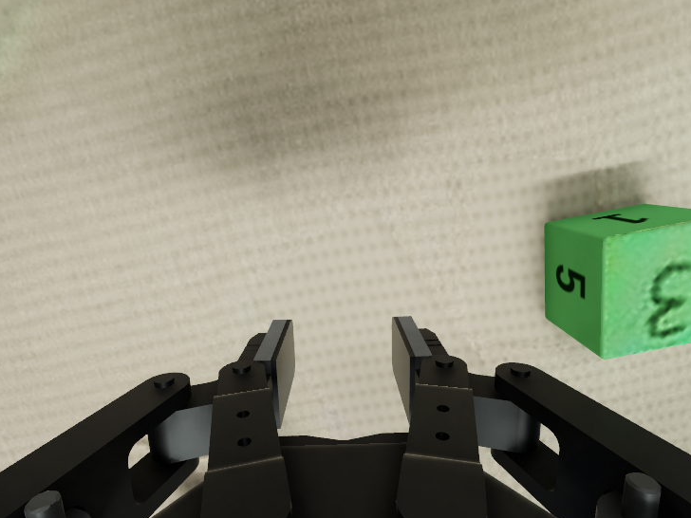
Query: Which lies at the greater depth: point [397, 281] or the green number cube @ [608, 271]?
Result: Point [397, 281].
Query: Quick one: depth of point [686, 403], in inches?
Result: Around 11.9 inches.
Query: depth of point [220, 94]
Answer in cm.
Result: Around 25.6 centimetres.
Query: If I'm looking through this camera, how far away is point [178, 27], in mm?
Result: Around 248 millimetres.
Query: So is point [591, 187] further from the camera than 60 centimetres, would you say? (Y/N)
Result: N.
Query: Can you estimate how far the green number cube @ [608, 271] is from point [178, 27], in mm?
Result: Around 274 millimetres.
